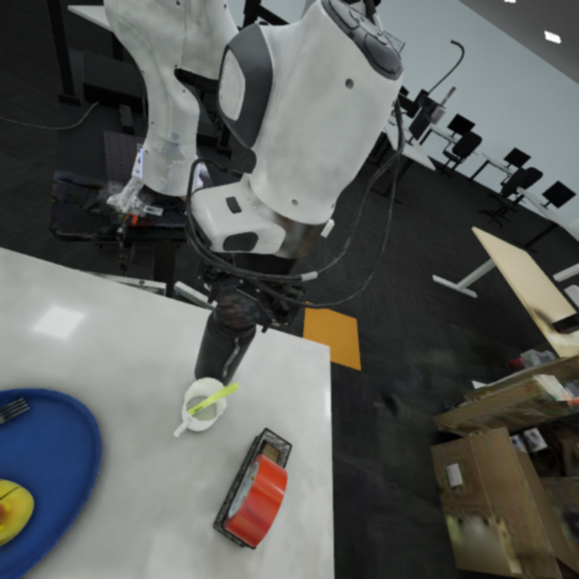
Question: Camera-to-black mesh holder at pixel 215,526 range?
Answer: 41 cm

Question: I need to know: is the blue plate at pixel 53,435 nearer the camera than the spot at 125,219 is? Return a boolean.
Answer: true

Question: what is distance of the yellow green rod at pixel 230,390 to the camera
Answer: 45 cm

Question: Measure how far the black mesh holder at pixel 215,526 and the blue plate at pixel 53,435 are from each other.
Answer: 29 cm

